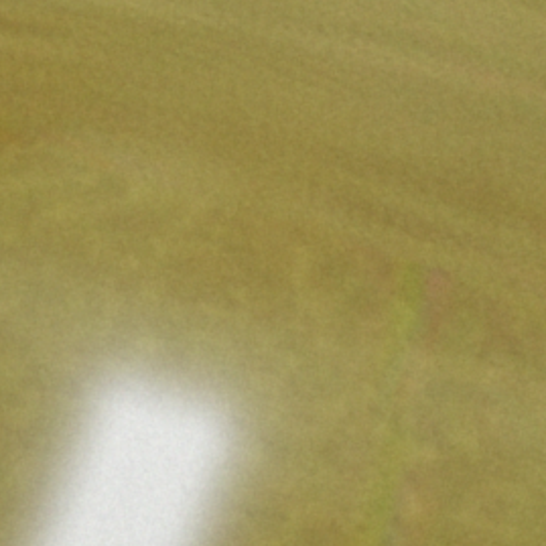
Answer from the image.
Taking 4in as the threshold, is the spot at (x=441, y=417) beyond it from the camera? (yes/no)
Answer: yes
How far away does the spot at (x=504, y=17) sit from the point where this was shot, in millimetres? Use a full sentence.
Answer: The estimated depth of the spot at (x=504, y=17) from the camera is 187mm.
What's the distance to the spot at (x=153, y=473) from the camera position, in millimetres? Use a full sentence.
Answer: Seen from the camera, the spot at (x=153, y=473) lies at a depth of 147mm.
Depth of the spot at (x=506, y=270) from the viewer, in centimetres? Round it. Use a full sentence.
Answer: From where the picture was taken, the spot at (x=506, y=270) is about 16cm away.
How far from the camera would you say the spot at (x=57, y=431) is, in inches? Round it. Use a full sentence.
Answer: The distance from the camera to the spot at (x=57, y=431) is 6in.
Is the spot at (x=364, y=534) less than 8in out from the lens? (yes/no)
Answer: yes
